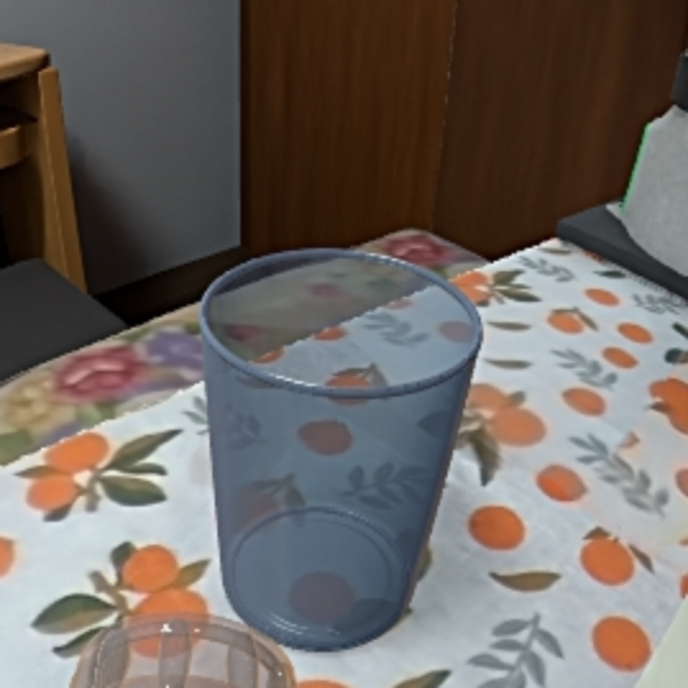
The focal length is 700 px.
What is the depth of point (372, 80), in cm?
141.9
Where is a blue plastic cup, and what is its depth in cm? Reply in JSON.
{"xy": [300, 359], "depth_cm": 20.9}
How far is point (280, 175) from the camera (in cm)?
180.7
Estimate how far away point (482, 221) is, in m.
1.06
